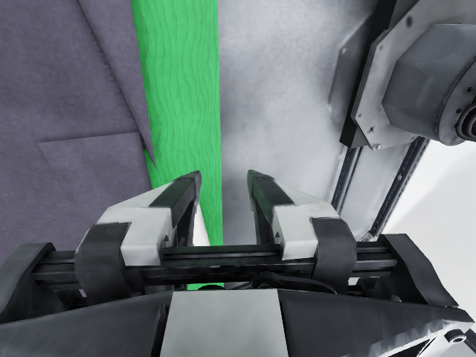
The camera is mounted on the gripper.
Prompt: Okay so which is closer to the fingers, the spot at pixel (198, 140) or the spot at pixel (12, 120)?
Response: spot at pixel (198, 140)

